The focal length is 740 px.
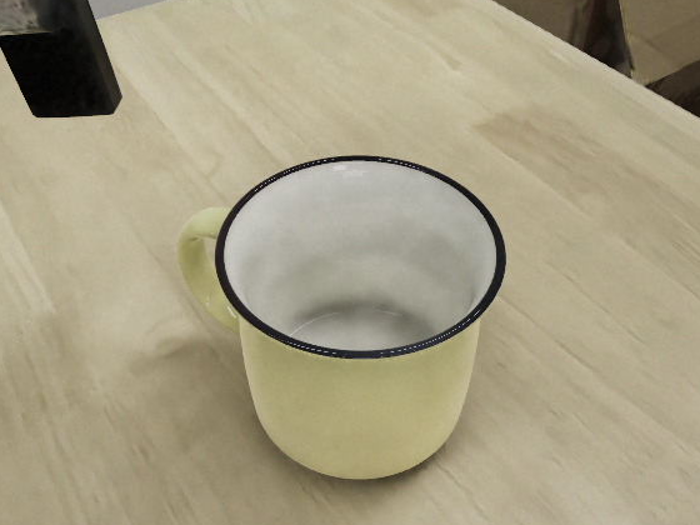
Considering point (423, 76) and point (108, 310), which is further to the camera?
point (423, 76)

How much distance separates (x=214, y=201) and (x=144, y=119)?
0.09 meters

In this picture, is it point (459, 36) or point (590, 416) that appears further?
point (459, 36)

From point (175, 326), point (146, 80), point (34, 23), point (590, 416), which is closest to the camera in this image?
point (34, 23)

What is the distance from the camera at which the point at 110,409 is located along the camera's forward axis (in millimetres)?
303

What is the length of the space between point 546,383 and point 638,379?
0.04 meters

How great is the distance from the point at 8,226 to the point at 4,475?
14.9 centimetres

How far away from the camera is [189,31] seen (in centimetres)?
52.9

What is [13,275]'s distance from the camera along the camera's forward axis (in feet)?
1.17

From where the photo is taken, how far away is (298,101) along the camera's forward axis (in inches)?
18.29

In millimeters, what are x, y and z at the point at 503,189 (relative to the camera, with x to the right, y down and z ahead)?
(82, -39, 403)

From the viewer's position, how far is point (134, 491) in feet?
0.91

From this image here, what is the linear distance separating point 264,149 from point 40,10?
0.921ft

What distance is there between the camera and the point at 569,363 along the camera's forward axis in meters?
0.32

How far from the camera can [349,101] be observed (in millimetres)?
464

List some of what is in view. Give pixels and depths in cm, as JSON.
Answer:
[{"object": "yellow mug", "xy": [375, 336], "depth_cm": 31.6}]

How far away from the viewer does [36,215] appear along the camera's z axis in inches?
15.32

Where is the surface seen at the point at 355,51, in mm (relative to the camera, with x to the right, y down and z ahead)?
(4, -144, 508)
